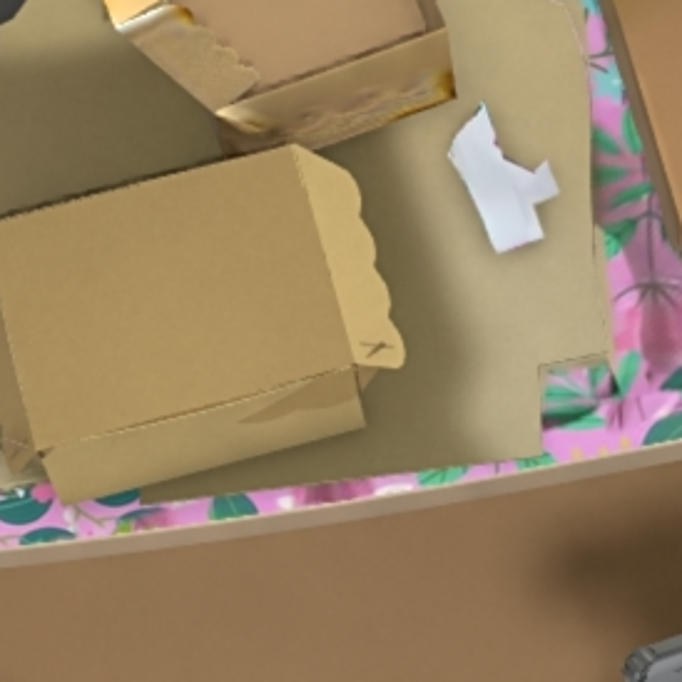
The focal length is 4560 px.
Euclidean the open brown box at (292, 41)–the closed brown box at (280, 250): 16 centimetres
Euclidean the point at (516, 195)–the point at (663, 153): 9 centimetres
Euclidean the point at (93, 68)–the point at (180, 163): 7 centimetres
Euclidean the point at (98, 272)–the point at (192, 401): 8 centimetres
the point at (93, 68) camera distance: 210 centimetres
